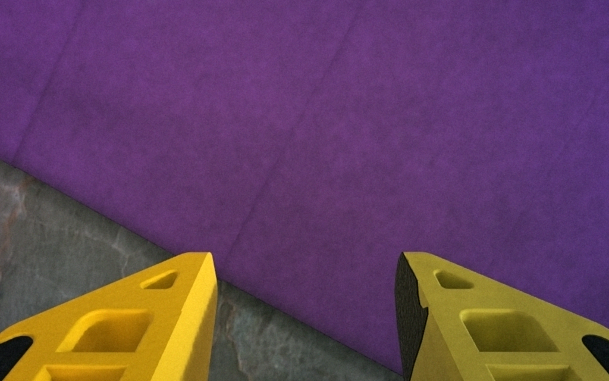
The side of the gripper that pixel (465,164) is on is the right.
The forward offset of pixel (465,164) from the gripper's fingertips along the gripper's axis is 55mm.
The distance from the camera to pixel (396,262) is 167mm.
Right now, pixel (191,162) is 75mm from the gripper tips.
Relative to the jaws, the side-to-side position of pixel (396,262) is 29mm right.
